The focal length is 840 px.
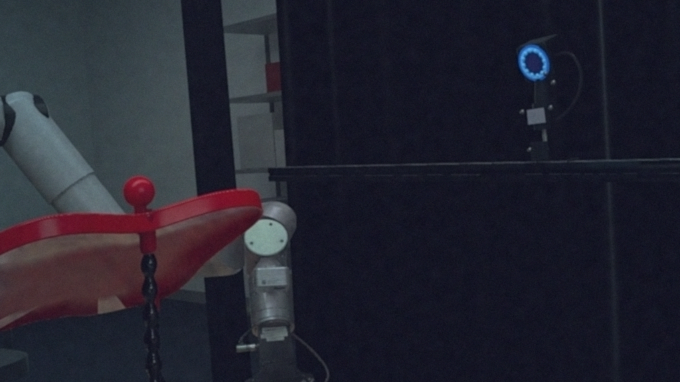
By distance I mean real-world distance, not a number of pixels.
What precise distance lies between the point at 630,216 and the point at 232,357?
1178 millimetres

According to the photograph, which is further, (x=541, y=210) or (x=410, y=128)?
(x=410, y=128)

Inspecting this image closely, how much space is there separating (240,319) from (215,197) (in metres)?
1.604

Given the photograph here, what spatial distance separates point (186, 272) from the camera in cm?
100.2

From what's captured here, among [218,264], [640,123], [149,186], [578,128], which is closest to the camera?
[149,186]

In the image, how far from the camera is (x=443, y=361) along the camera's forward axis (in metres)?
2.333

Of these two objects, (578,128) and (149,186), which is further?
(578,128)

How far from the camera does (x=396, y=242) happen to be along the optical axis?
95.55 inches

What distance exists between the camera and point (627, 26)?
1698 millimetres

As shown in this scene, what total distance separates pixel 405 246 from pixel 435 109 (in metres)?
0.397

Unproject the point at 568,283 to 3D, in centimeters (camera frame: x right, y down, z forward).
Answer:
(54.1, 22.0, 200.2)

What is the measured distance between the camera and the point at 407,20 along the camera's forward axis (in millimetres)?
2316

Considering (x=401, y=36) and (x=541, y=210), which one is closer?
(x=541, y=210)

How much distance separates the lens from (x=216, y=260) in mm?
1208

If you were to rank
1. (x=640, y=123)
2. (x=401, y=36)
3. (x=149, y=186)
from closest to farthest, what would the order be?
1. (x=149, y=186)
2. (x=640, y=123)
3. (x=401, y=36)

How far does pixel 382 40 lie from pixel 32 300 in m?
1.677

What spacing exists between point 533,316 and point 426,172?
1.521 ft

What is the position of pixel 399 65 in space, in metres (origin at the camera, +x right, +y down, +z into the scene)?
(0.165, -0.349, 2.342)

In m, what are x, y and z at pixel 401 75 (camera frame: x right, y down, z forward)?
(0.170, -0.322, 2.341)

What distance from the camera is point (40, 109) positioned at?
1362 millimetres

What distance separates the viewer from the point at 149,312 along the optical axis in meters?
0.799

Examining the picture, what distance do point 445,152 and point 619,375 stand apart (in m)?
0.772

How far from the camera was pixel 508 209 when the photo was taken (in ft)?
6.959
